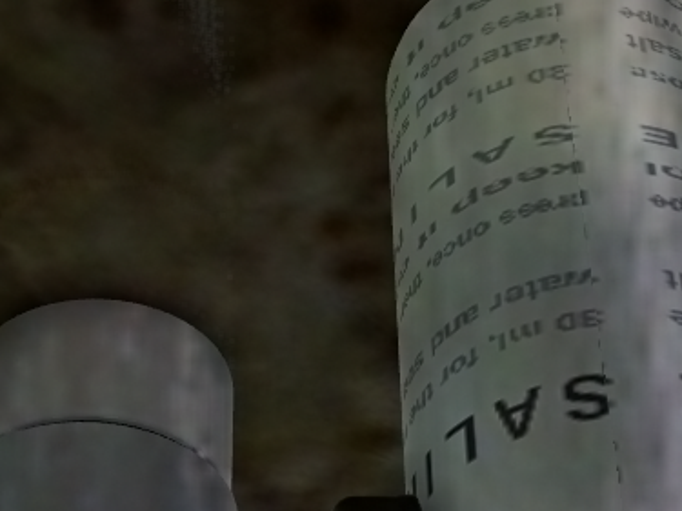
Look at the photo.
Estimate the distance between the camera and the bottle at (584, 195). It's about 16.8 cm away.
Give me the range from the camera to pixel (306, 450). 26.8 cm, roughly.
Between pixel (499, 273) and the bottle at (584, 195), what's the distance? Roughly 1.0 cm.
